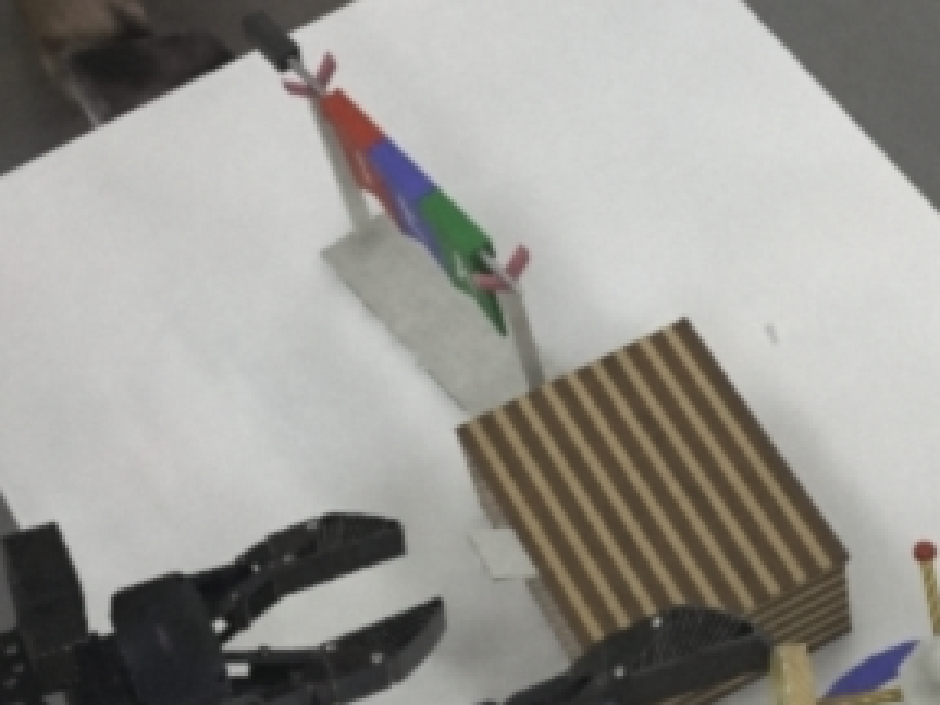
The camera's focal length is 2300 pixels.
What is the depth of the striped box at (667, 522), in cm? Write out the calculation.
Actual size ≈ 16.0 cm
Opposite edges: (532, 590), (786, 463)
Size in pixels = √((786 - 532)² + (590 - 463)²) = 284 px
Depth = focal length · actual size / size in pixels = 2300 · 16.0 / 284 = 129.6 cm
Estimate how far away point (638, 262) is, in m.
1.498
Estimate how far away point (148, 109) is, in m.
1.619
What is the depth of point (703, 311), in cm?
147.0
